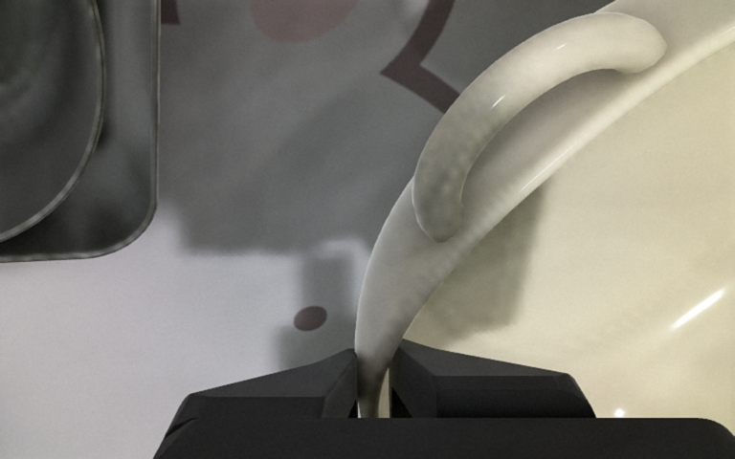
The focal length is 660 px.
[request] Camera distance of the point at [201, 425], in cm?
[reply] ~7.9 cm
[request] I need to know which is nearer the camera, the point at [55, 219] or the point at [175, 284].
[reply] The point at [55, 219]
[request] Which is nearer in depth, the point at [345, 157] or the point at [450, 316]?
[reply] The point at [450, 316]
[request] Which one is more in the foreground, the point at [425, 384] or the point at [622, 387]?
[reply] The point at [425, 384]
[request] Checking: how far is the point at [622, 387] from the point at [55, 219], in cm?
[reply] ~19.6 cm
